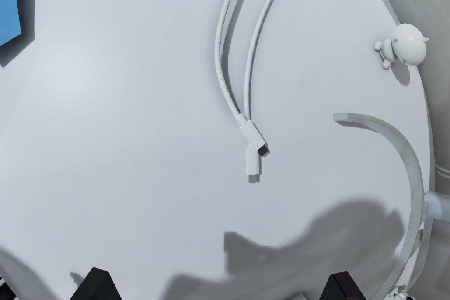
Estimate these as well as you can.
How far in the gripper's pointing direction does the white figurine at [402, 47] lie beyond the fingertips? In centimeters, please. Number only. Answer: 9.2
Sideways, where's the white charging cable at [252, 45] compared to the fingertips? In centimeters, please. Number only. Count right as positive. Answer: 2.5
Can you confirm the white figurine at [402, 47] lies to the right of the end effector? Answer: yes
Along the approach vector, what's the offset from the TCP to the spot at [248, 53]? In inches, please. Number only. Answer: 3.9
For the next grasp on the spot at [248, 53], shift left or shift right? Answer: right
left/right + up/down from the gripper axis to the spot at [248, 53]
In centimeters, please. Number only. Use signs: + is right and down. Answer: [2.1, -11.6]
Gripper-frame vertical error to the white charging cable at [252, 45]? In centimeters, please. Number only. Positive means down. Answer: -12.4
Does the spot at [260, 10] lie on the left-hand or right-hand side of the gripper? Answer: right
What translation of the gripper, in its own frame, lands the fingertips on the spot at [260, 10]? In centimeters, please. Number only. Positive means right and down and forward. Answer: [3.5, -16.2, 10.7]
